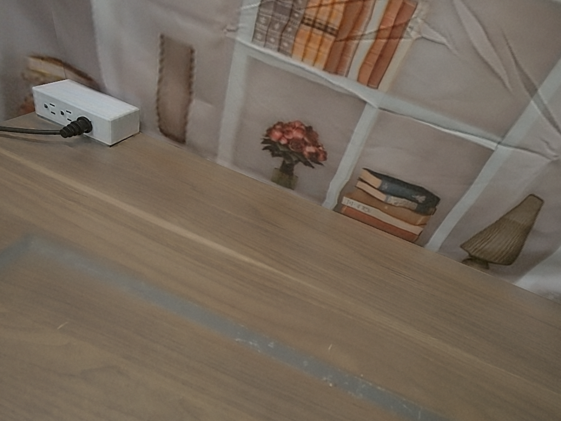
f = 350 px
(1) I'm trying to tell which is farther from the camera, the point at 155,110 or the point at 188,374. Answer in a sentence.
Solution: Comparing the point at 188,374 and the point at 155,110, the more distant object is the point at 155,110.
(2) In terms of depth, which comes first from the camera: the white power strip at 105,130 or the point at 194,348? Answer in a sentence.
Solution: Between the point at 194,348 and the white power strip at 105,130, the nearer to the camera turns out to be the point at 194,348.
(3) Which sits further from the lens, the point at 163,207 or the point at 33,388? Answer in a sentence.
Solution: Of the point at 33,388 and the point at 163,207, the camera is farther from the point at 163,207.
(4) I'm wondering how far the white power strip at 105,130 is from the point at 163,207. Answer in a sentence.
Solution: The point at 163,207 and the white power strip at 105,130 sit about 168 millimetres from each other.
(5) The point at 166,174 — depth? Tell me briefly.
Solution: The depth of the point at 166,174 is 519 millimetres.
